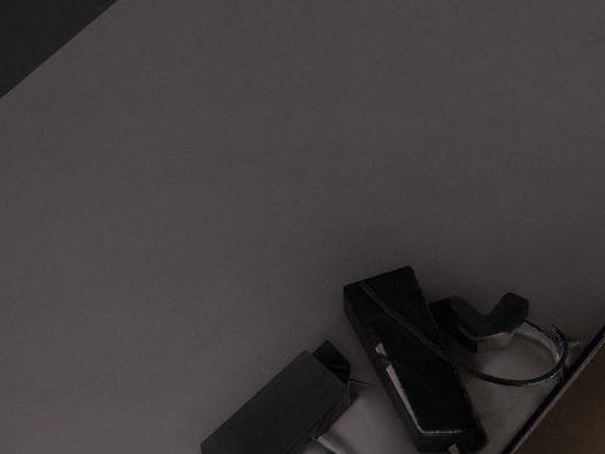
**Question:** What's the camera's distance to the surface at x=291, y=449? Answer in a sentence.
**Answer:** The estimated depth of the surface at x=291, y=449 from the camera is 139 centimetres.

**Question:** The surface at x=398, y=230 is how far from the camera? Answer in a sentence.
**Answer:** Along the camera's viewing axis, the surface at x=398, y=230 is 157 centimetres out.

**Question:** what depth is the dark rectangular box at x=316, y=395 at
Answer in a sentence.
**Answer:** The picture puts the dark rectangular box at x=316, y=395 at a depth of 141 centimetres.

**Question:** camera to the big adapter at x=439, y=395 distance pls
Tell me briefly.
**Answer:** The depth at the big adapter at x=439, y=395 is 139 centimetres.

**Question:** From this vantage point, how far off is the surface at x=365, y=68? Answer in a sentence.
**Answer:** From the viewpoint of this photo, the surface at x=365, y=68 is 171 centimetres away.

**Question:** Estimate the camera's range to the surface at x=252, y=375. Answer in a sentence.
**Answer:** The surface at x=252, y=375 lies at roughly 147 centimetres from the camera.

